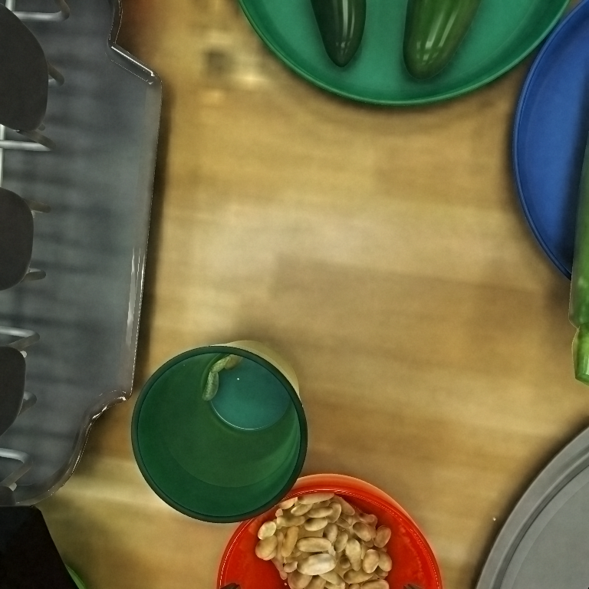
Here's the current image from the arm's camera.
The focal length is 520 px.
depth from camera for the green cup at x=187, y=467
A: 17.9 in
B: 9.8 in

B

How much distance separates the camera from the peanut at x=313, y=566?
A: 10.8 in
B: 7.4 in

A

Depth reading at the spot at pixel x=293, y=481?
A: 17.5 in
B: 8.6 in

B

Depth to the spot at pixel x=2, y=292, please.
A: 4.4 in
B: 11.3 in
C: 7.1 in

B

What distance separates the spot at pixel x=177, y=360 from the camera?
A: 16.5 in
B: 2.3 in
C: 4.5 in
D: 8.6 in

D

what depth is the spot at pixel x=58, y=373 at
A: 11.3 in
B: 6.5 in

A

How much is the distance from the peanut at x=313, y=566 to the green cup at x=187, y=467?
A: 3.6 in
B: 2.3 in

A

